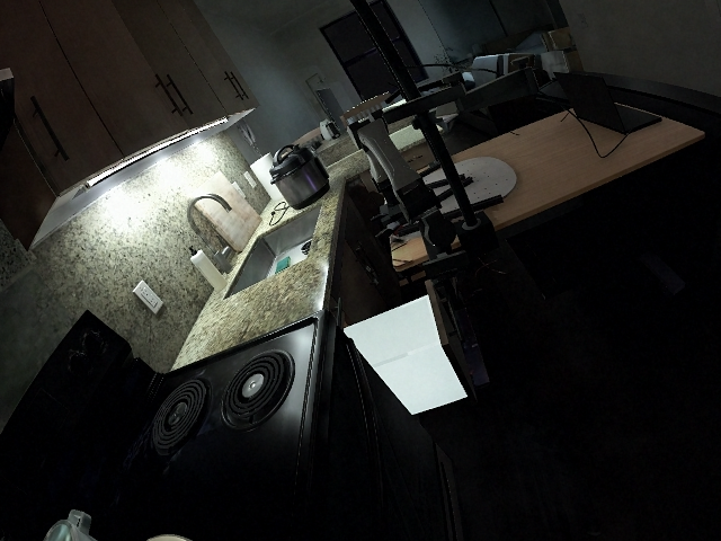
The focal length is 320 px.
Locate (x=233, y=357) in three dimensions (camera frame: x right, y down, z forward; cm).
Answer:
(-27.9, 19.2, 65.7)

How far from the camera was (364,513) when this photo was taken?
39.1cm

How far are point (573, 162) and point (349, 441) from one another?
992 mm

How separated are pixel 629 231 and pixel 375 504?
4.430 ft

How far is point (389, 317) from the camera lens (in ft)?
2.967

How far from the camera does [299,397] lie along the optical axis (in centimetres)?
47.1

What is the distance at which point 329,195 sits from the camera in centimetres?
146.1

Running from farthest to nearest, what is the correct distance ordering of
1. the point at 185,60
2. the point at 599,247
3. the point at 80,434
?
the point at 185,60, the point at 599,247, the point at 80,434

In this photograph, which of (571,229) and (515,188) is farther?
(571,229)

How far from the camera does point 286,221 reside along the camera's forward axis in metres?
1.519

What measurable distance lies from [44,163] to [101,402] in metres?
0.565

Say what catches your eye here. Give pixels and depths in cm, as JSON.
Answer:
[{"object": "laptop", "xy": [603, 109], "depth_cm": 82.4}, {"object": "black oven", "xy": [363, 437], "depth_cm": 50.5}]

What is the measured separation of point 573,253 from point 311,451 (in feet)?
3.990

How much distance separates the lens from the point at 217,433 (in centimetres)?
48.5

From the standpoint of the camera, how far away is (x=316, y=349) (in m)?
0.531

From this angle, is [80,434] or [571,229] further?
[571,229]

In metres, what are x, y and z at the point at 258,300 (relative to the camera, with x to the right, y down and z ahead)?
(-0.314, 0.092, 0.962)

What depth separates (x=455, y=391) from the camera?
828 mm
